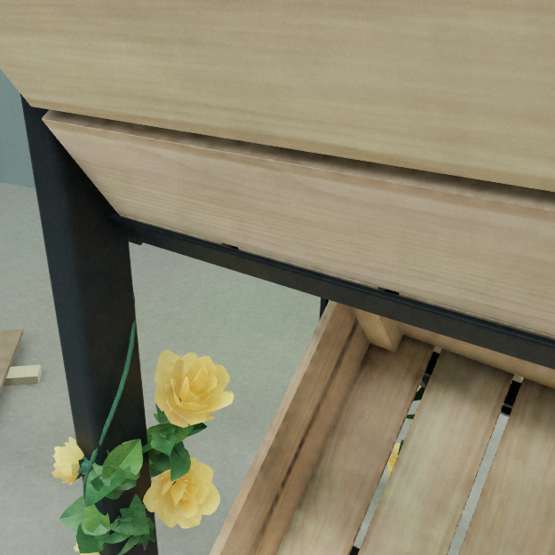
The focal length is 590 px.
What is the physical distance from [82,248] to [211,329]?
1.404m

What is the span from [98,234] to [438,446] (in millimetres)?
384

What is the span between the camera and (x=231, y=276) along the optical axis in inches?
78.55

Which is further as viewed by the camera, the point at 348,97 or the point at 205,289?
the point at 205,289

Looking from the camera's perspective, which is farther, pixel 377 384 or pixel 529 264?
pixel 377 384

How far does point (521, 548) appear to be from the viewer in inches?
19.34

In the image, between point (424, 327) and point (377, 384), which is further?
point (377, 384)

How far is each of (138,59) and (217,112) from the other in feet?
0.091

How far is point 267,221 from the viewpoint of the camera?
0.222 m

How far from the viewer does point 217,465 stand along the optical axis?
119.7 cm

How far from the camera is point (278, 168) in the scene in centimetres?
18.8

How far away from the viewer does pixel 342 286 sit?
22.9cm

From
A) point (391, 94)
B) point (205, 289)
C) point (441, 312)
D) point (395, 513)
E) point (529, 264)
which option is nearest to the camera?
point (391, 94)

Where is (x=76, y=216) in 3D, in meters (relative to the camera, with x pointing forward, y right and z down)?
(0.277, -0.094, -0.029)

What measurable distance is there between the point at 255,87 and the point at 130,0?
0.039m

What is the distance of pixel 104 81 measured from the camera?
0.195 m

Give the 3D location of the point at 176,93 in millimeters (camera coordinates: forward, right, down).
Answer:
(181, -31, -56)

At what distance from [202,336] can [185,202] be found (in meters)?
1.422

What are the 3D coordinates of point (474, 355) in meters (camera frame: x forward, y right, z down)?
(0.551, 0.180, 0.072)

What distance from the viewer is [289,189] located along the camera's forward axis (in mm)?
196

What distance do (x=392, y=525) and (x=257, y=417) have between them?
32.65 inches

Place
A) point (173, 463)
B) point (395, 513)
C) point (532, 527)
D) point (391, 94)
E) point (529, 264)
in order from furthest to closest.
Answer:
point (395, 513) → point (532, 527) → point (173, 463) → point (529, 264) → point (391, 94)

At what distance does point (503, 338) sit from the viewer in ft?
0.661
